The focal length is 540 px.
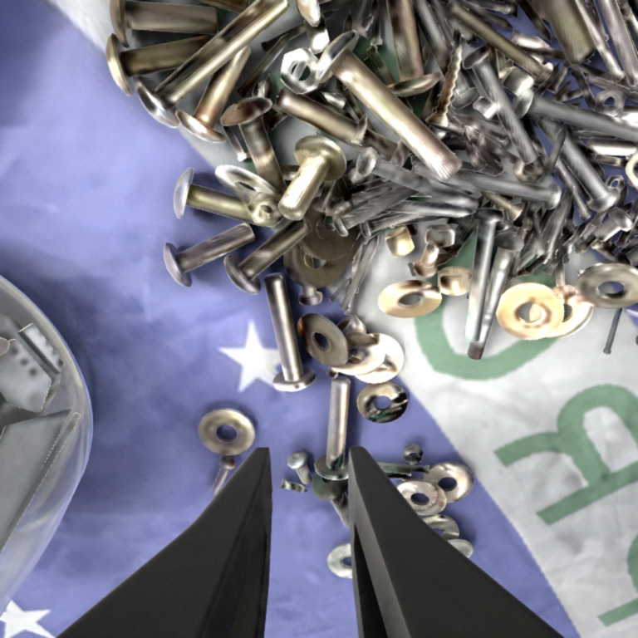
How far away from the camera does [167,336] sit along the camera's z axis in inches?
6.04

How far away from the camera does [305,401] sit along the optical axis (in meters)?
0.162

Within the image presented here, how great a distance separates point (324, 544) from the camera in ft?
0.619

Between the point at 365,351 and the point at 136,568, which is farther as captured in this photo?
the point at 136,568

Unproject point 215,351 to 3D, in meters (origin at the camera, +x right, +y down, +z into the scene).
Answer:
(-0.030, 0.009, 0.155)

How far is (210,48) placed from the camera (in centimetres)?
11.1

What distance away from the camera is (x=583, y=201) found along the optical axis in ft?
0.438

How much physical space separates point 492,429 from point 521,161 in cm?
8.1

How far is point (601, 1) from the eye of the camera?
0.111m

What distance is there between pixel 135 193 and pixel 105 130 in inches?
0.62

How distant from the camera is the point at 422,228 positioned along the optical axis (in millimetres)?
138

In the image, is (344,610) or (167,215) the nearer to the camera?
(167,215)

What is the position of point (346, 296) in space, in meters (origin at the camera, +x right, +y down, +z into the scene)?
(0.007, -0.006, 0.141)

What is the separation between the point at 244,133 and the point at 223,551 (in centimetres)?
8.9

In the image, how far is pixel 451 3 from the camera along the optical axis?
0.113m

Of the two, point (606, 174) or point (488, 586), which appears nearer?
point (488, 586)

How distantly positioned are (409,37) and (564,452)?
12.9 centimetres

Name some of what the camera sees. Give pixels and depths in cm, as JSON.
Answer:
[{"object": "bolt", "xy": [340, 394], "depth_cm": 15.3}]
